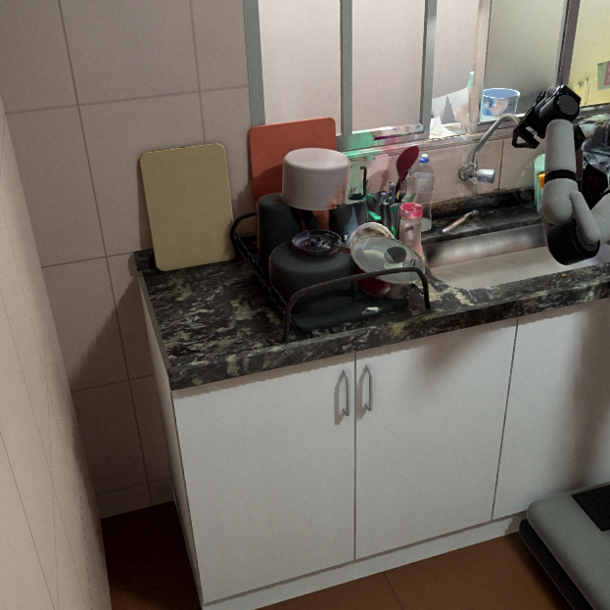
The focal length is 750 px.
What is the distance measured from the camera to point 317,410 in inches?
73.33

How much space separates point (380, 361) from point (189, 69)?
34.80 inches

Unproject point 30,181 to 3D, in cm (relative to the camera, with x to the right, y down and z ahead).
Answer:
(-70.0, -31.5, 190.5)

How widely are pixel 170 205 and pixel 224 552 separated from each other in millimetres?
944

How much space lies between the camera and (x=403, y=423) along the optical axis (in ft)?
6.491

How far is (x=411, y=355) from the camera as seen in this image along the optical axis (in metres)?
1.875

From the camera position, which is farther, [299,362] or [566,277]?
[566,277]

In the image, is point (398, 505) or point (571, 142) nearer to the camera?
point (571, 142)

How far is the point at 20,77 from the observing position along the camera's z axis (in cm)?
178.3

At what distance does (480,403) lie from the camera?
6.676ft

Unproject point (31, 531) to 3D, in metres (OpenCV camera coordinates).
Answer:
(-0.353, 0.292, 0.964)

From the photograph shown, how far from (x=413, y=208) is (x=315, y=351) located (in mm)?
548

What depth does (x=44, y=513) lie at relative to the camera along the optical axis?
112.0 centimetres

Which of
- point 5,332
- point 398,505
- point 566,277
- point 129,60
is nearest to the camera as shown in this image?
point 5,332

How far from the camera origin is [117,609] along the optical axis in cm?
218.6

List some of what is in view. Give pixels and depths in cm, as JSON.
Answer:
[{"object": "black round disc", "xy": [333, 239], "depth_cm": 188.0}, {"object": "whitish-grey pot", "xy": [310, 174], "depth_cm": 186.2}, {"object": "beige cutting board", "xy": [188, 205], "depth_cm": 203.2}, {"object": "black dish rack", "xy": [309, 322], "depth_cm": 178.6}]

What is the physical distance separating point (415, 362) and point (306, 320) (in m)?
0.311

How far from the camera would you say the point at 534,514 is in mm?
2217
